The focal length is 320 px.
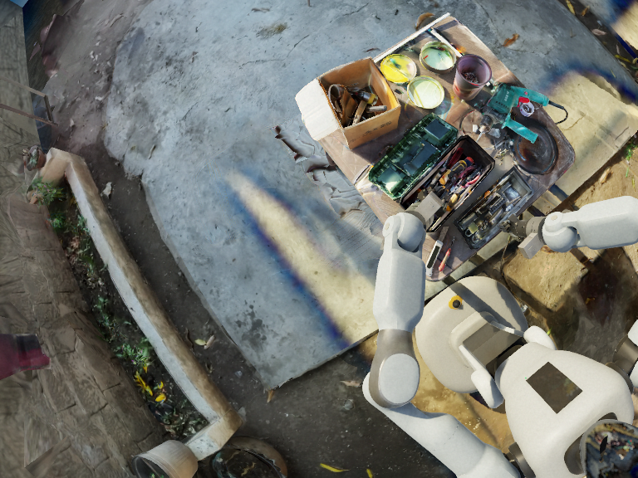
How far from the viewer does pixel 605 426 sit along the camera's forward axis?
317mm

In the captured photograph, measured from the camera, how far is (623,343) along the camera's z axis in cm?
45.4

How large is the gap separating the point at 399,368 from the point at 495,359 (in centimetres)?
53.1

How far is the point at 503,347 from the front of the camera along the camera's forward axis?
880 mm

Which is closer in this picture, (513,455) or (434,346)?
(513,455)

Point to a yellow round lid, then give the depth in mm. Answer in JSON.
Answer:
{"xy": [394, 69], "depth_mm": 1030}

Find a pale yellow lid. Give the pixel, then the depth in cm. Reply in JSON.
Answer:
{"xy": [424, 95], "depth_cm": 100.9}

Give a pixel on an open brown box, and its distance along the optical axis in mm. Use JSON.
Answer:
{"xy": [362, 76], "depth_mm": 977}

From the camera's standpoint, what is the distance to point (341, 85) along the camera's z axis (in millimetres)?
975

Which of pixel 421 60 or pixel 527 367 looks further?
pixel 421 60

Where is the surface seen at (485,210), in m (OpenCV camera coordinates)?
(0.552, -0.095, 0.967)

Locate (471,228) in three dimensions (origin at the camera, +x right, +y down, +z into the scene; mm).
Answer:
(493, -34, 962)

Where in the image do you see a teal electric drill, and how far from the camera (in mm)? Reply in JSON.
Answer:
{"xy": [504, 96], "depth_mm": 899}

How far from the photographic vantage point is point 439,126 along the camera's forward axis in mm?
938

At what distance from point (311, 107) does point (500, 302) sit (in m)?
1.23

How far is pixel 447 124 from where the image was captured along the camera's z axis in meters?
0.94

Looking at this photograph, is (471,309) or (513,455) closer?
(513,455)

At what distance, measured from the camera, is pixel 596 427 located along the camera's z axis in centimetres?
33.2

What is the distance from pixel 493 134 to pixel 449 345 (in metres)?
0.98

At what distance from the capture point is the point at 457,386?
1399 mm

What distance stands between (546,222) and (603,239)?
158 mm
